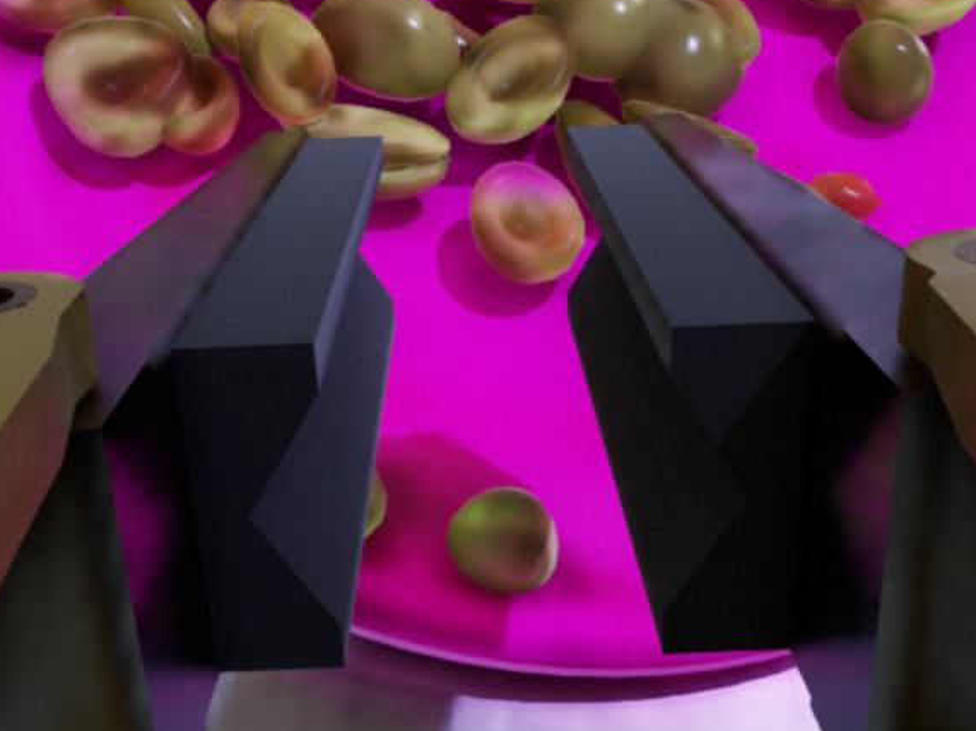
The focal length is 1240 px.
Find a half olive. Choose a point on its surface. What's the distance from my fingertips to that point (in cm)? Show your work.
Where the fingertips would meet: at (478, 232), depth ≈ 12.8 cm
Half olive: at (542, 216), depth ≈ 16.5 cm
Ahead = object depth − fingertip depth = 16.5 − 12.8 = 3.7 cm
Right of the fingertips ≈ 0.9 cm
Down from the fingertips ≈ -0.9 cm
Distance = √(ahead² + right² + down²) = √(3.7² + 0.9² + (-0.9)²) = 3.9 cm
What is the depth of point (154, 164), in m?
0.174
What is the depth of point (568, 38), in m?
0.173
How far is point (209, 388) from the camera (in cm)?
6.5
